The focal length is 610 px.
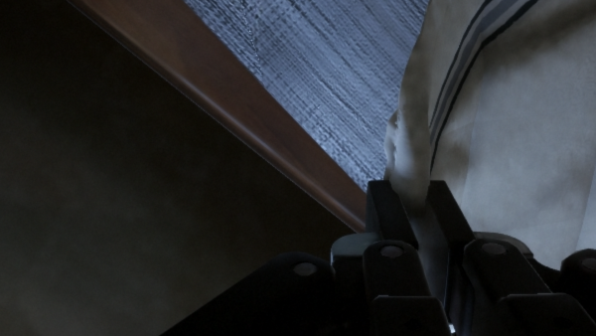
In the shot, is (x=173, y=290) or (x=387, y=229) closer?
(x=387, y=229)

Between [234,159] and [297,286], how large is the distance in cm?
34.7

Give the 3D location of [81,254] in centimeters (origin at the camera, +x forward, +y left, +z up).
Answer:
(28.1, 9.9, -4.0)

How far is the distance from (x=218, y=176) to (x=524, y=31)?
0.247 m

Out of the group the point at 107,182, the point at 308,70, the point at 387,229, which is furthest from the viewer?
the point at 107,182

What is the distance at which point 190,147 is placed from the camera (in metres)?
0.423

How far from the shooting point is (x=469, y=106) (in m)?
0.219

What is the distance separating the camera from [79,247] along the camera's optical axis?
11.15 inches

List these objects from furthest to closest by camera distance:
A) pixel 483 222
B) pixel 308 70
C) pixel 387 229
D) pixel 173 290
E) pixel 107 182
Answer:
1. pixel 107 182
2. pixel 173 290
3. pixel 308 70
4. pixel 483 222
5. pixel 387 229

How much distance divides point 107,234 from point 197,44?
0.105 metres

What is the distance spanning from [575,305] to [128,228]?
10.03 inches

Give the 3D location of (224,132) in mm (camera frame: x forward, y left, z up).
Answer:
(478, 57, 28)

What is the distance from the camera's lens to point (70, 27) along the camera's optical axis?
0.432 metres

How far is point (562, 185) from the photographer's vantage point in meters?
0.259

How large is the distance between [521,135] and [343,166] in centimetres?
8.1

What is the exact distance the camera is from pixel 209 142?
44.7 centimetres

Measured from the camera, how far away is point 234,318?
0.104 metres

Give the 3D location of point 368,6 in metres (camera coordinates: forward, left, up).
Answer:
(0.258, -0.029, 0.068)

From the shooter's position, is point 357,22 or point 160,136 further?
point 160,136

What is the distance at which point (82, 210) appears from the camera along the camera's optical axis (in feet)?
0.994

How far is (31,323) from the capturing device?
0.775ft

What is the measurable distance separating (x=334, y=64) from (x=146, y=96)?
20.7cm

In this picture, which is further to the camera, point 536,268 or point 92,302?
point 92,302
